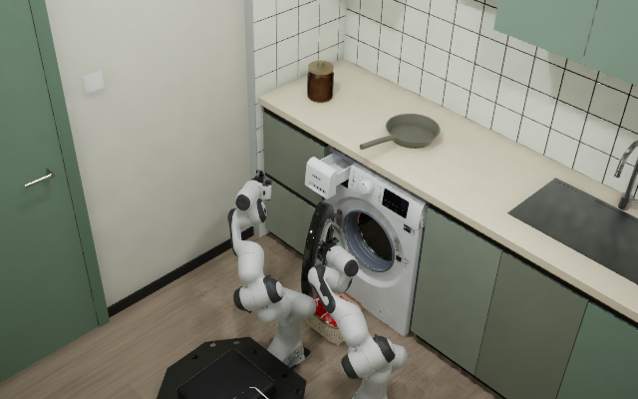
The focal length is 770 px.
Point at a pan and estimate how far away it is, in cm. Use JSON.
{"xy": [409, 124], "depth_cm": 371.1}
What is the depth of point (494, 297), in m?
3.267
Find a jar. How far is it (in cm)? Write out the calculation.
Pixel: (317, 77)
Opposite edges: (320, 59), (320, 102)
Apparent size = 102 − 59 = 43 px
True size ≈ 21.3 cm
Depth = focal length × true size / apparent size = 770 × 21.3 / 43 = 381.4 cm
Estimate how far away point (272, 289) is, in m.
3.190
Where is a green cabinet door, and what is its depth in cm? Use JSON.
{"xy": [539, 303], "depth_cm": 309.1}
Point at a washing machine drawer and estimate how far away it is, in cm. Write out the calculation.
Pixel: (325, 172)
Opposite edges: (307, 162), (341, 182)
Apparent size = √((341 − 307)² + (182 − 162)²) = 39 px
True size ≈ 18.5 cm
Depth = focal length × true size / apparent size = 770 × 18.5 / 39 = 365.3 cm
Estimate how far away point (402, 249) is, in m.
3.606
